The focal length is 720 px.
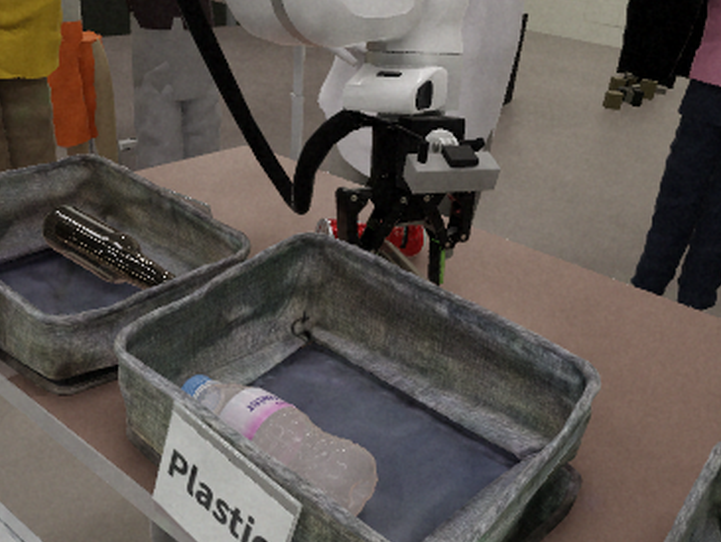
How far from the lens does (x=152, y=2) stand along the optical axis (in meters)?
2.205

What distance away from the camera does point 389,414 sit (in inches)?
23.40

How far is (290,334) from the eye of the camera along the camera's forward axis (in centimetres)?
66.7

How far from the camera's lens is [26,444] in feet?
5.754

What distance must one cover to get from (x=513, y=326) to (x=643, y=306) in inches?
13.78

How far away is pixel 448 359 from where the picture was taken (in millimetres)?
593

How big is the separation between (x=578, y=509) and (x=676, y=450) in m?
0.129

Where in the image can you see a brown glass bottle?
[93,235]

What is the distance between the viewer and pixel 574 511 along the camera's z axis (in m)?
0.514

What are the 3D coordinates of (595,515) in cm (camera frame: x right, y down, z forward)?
(17.2, 17.9, 51.3)

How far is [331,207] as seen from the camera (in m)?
1.001

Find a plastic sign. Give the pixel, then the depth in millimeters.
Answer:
[259,509], 412 millimeters

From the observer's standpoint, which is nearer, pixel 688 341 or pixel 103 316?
pixel 103 316

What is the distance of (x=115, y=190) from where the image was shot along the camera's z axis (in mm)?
837

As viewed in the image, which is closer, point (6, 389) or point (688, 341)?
point (6, 389)

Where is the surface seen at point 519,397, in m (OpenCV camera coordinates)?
(0.125, 0.100, 0.561)

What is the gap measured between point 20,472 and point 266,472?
1.501 metres

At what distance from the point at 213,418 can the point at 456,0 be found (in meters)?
0.407
